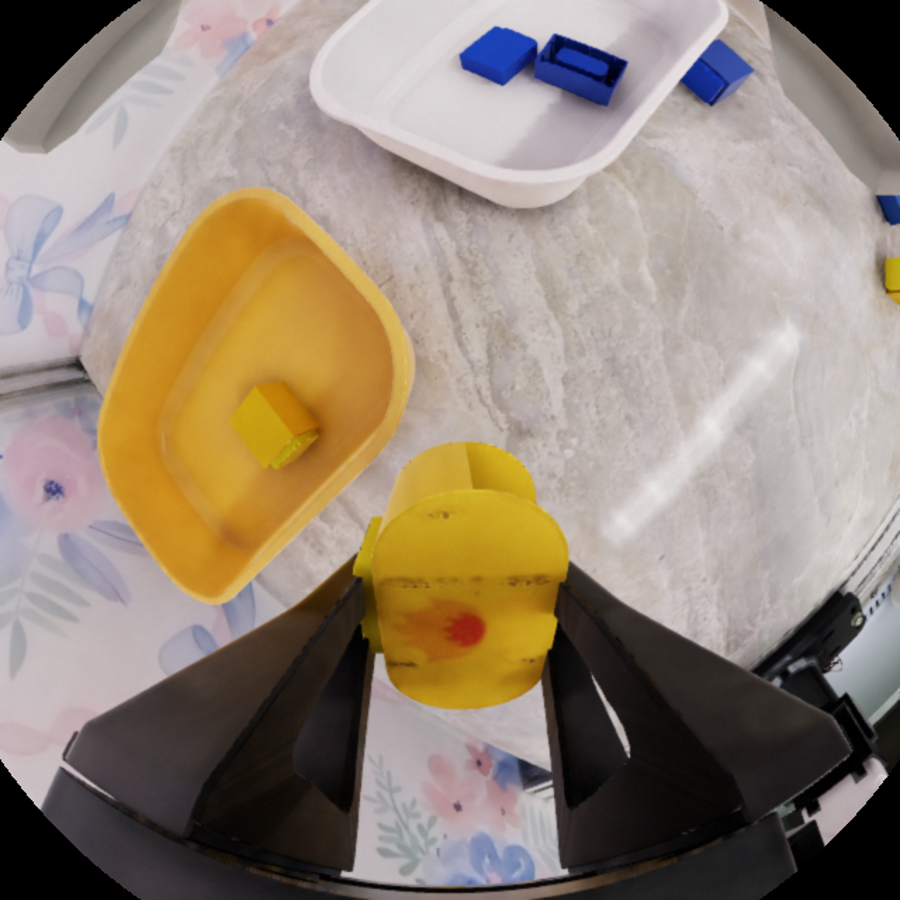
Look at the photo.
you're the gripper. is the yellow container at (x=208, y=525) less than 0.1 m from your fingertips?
no
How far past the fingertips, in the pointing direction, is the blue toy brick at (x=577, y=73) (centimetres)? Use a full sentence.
To be level with the blue toy brick at (x=577, y=73), the gripper must still advance 13.3 cm.
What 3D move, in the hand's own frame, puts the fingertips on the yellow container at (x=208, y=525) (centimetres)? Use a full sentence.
The hand-frame displacement from the fingertips to the yellow container at (x=208, y=525) is 19.7 cm left, 9.8 cm down and 13.7 cm forward.
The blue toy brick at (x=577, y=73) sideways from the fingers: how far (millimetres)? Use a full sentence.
Taken left-right from the claw, the blue toy brick at (x=577, y=73) is located 69 mm right.
